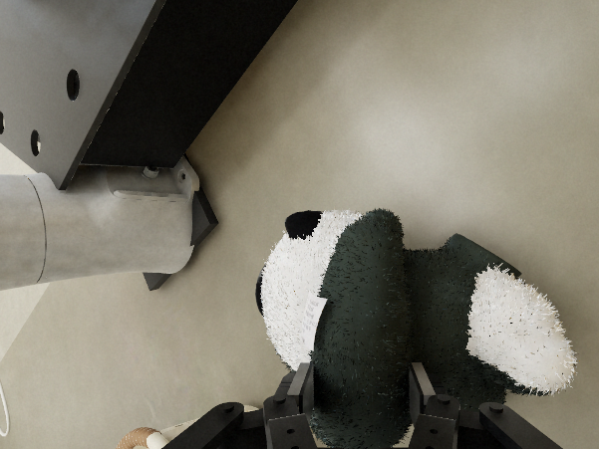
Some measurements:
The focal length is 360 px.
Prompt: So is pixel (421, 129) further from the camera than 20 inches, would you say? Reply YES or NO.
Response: NO

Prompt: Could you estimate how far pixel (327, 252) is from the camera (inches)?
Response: 8.0 inches

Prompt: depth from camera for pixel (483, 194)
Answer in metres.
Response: 0.242 metres

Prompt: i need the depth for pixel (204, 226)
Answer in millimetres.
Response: 446 millimetres

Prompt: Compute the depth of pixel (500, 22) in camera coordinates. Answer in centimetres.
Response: 22.5 centimetres

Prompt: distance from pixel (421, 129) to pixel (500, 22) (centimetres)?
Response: 9.0 centimetres

